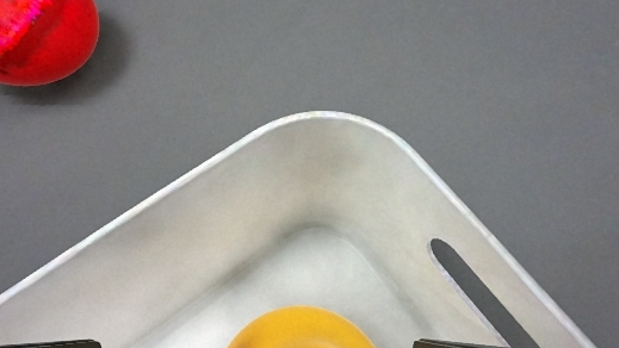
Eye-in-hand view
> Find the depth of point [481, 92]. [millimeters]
257 mm.
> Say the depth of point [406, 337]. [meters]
0.204 m.
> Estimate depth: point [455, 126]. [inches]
9.8 in.
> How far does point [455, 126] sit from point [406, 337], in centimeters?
12.5 cm.
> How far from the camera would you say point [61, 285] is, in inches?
5.3 in.
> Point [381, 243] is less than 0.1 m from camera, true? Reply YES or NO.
NO.
